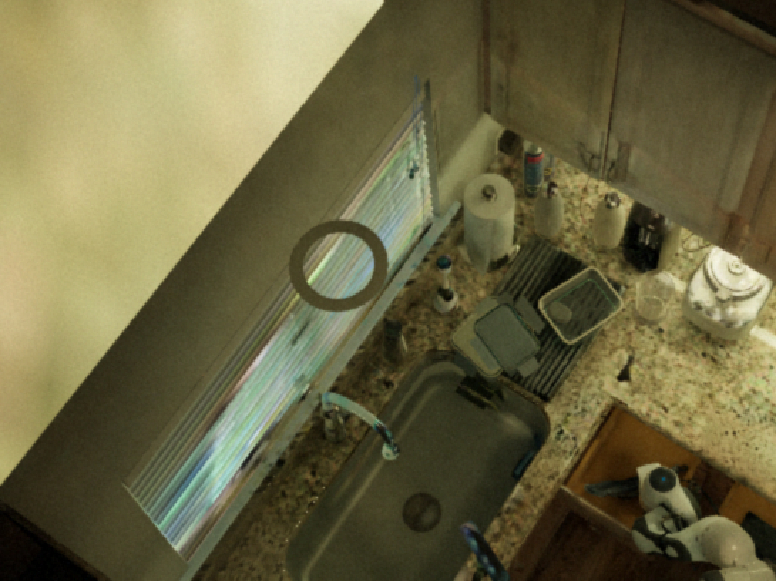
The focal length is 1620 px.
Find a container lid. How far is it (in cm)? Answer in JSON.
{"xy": [497, 342], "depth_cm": 448.2}
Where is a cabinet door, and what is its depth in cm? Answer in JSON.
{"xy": [664, 111], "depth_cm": 369.2}
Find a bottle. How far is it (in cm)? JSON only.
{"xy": [548, 210], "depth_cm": 447.3}
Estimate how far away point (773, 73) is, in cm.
327.3
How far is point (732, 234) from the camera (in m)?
4.010
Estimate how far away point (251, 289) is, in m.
3.430
